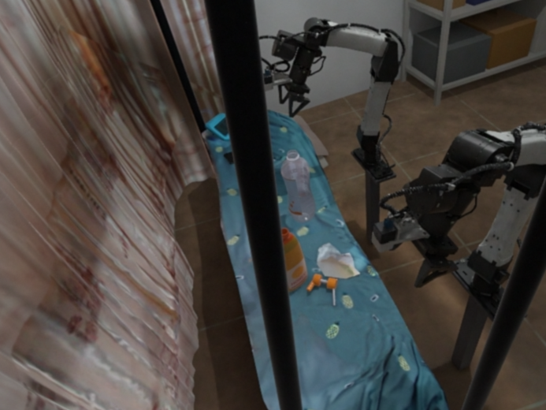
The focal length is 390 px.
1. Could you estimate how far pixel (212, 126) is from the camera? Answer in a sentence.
It's 69.6 in away.
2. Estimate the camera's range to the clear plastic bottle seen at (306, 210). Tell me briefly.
Maybe 49.3 in.
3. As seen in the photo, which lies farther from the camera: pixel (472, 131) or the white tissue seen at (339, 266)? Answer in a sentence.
It's the white tissue seen at (339, 266).
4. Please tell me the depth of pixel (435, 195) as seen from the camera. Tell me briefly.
About 22.8 in from the camera.
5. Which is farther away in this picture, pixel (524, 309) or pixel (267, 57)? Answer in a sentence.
Pixel (267, 57) lies farther out.
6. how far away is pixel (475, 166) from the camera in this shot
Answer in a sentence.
I'd say 23.6 in.
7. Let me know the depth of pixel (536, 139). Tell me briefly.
26.2 in.
